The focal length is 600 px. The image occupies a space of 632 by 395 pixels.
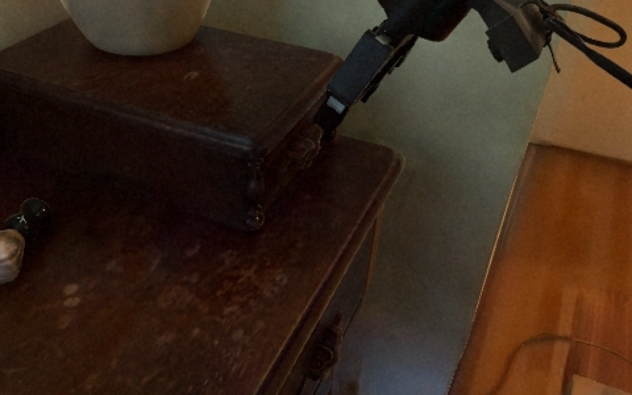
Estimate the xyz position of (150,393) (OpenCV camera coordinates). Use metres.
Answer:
(-0.135, 0.160, 0.484)

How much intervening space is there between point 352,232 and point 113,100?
0.29m

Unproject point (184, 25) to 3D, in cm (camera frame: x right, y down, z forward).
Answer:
(-15.4, -20.1, 69.4)

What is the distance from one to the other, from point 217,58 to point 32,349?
0.38 meters

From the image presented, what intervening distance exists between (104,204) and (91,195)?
0.03 metres

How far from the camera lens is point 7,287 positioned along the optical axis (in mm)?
565

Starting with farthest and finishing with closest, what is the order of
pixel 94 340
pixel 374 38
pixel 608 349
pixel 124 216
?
pixel 608 349 > pixel 124 216 > pixel 94 340 > pixel 374 38

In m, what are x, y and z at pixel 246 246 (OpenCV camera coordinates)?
(-0.074, 0.052, 0.633)

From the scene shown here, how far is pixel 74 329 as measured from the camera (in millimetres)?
530

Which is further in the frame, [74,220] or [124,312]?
[74,220]

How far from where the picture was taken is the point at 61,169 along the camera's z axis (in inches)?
28.37

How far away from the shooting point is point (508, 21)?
444mm

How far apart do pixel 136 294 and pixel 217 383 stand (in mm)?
132

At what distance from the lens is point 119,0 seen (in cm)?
62.5

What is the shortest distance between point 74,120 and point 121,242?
155 mm

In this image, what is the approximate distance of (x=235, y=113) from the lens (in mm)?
614

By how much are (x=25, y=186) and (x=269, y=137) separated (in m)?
0.32

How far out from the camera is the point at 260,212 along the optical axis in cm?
64.0

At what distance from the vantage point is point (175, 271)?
597 mm

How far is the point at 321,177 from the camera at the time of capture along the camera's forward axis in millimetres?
743

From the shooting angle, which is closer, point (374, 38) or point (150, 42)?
point (374, 38)

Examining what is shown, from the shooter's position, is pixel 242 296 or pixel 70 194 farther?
pixel 70 194

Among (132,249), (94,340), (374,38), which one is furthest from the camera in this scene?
(132,249)
